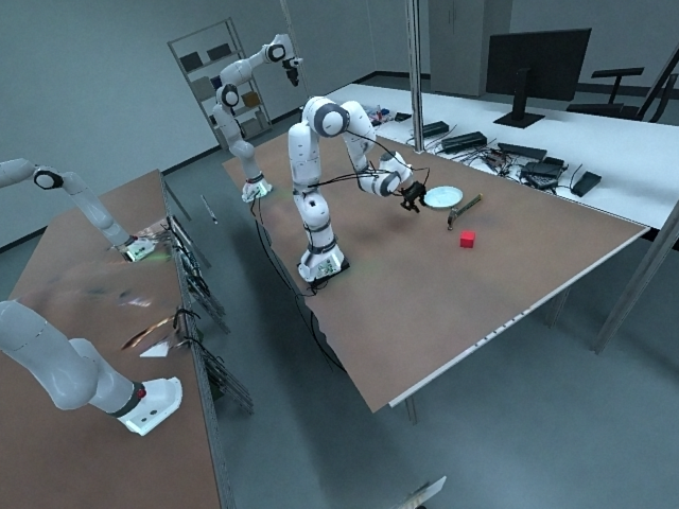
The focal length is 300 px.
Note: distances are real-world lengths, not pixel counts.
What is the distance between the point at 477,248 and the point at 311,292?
73.1 centimetres

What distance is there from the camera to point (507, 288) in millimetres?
1129

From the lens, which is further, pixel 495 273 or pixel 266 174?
pixel 266 174

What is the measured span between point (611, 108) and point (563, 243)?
4.385ft

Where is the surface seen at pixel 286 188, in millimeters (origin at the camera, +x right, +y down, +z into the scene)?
(-390, -482, 2124)

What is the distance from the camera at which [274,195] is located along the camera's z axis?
2090mm

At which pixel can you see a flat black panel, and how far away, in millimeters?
[511,148], 1766 millimeters

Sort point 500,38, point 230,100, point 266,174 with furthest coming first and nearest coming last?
1. point 266,174
2. point 500,38
3. point 230,100

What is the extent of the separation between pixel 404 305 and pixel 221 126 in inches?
61.47

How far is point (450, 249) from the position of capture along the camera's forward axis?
132.9 cm

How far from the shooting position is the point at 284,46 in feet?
5.865

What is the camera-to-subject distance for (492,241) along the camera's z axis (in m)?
1.310

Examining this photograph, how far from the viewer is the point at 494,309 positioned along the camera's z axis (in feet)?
3.548

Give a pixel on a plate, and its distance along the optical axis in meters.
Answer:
(434,197), 1.620 meters

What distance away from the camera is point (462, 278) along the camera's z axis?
3.957 ft

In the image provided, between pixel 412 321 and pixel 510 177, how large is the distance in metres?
1.004

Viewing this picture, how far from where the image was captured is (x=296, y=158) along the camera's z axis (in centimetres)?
102.8

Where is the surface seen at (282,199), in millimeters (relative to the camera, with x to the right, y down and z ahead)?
(-400, -377, 2014)
